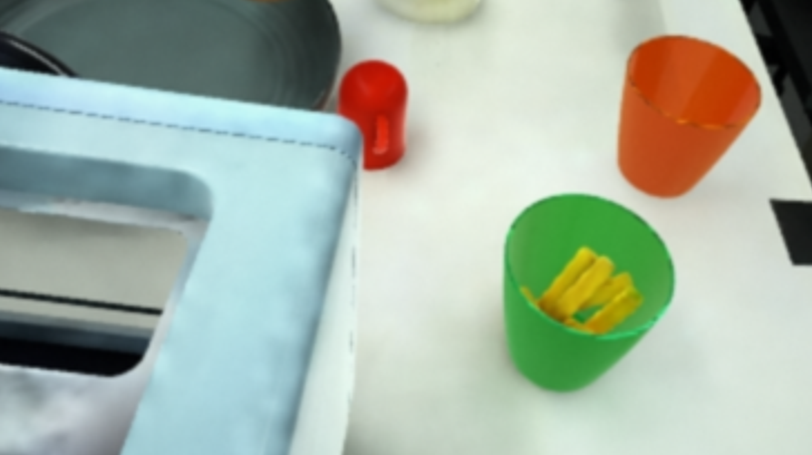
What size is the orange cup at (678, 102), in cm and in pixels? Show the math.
Actual span: about 9.8 cm
Opposite edges: (624, 176), (720, 47)
Span in the image = sqrt((720 - 624)^2 + (176 - 47)^2) = 161 px
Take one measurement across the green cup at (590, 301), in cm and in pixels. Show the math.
Actual span: about 8.9 cm
Opposite edges: (590, 194), (590, 383)
Span in the image = 383 - 194 = 189 px
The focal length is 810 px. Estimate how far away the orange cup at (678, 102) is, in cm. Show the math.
Depth = focal length * actual span / span in the image = 810 * 9.8 / 161 = 49.3 cm
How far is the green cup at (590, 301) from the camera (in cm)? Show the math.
Depth = focal length * actual span / span in the image = 810 * 8.9 / 189 = 38.1 cm
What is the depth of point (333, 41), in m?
0.532
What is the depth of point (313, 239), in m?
0.203
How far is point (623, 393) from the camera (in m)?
0.406
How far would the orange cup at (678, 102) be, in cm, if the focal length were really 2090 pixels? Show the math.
Depth = focal length * actual span / span in the image = 2090 * 9.8 / 161 = 127.2 cm
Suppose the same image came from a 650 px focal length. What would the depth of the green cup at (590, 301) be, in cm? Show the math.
Depth = focal length * actual span / span in the image = 650 * 8.9 / 189 = 30.6 cm
